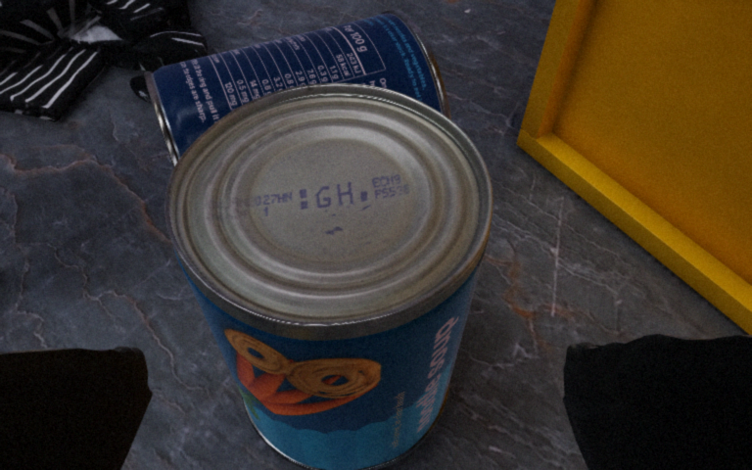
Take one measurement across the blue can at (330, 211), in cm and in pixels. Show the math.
Physical span ≈ 12.8 cm
Edges: (277, 91), (430, 432)
Span in pixels = sqrt((430 - 277)^2 + (432 - 91)^2) = 374 px
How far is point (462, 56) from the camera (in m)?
0.370
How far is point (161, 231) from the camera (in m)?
0.279
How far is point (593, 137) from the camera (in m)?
0.282
